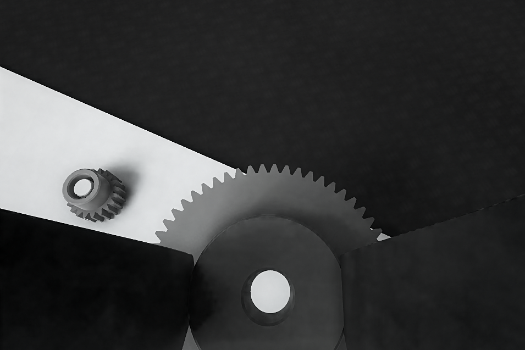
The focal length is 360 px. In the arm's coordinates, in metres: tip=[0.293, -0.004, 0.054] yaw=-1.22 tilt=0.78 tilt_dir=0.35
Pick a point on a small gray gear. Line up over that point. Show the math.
Small gray gear: pixel (111, 190)
Spot straight below the gripper: (269, 284)
Error right in the picture ≈ -0.070 m
Error up in the picture ≈ 0.037 m
Picture right, in the arm's axes = (cos(yaw), sin(yaw)) = (cos(-1.22), sin(-1.22)) = (0.344, -0.939)
Picture up, in the arm's axes = (-sin(yaw), cos(yaw)) = (0.939, 0.344)
Move = error right · picture right + error up · picture up = -0.070 · (0.344, -0.939) + 0.037 · (0.939, 0.344) = (0.011, 0.078) m
Goal = tip + move = (0.293, -0.004) + (0.011, 0.078) = (0.304, 0.074) m
Distance to move = √(0.011² + 0.078²) = 0.079 m
Lined up to begin with (within 0.02 m)? 0.079 ≥ 0.02, so no
